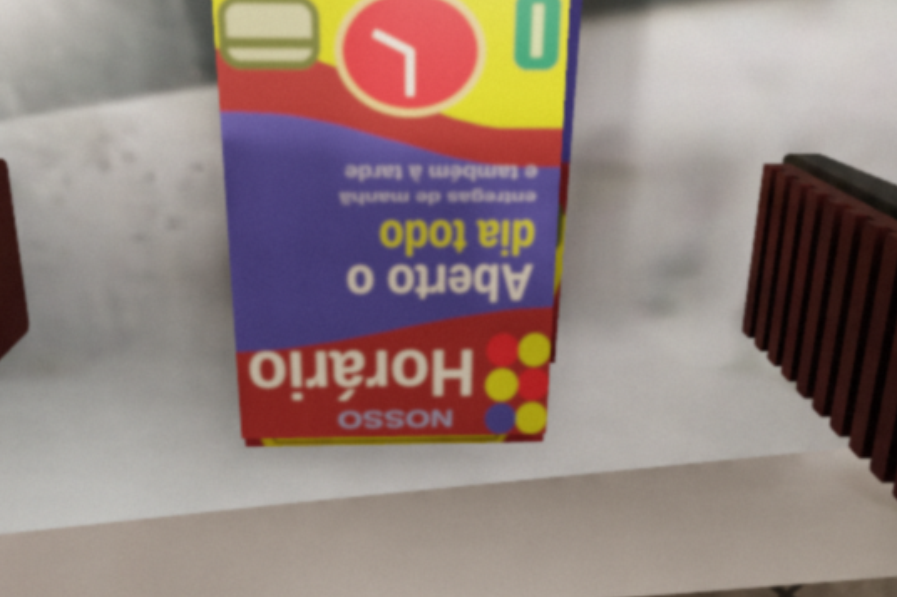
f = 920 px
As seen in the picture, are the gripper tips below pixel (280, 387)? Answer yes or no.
no

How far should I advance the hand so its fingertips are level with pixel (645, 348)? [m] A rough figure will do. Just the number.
0.06

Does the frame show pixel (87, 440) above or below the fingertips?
below

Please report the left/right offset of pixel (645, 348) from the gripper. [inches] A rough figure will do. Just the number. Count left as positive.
-2

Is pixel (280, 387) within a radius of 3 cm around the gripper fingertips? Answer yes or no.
no

